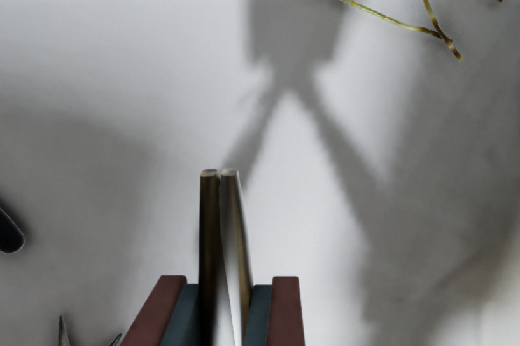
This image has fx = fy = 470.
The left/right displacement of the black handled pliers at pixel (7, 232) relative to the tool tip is 8 centimetres to the left.
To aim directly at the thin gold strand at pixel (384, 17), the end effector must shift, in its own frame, up.
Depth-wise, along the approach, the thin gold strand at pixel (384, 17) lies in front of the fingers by 6 centimetres.
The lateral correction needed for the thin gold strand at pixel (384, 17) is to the right.
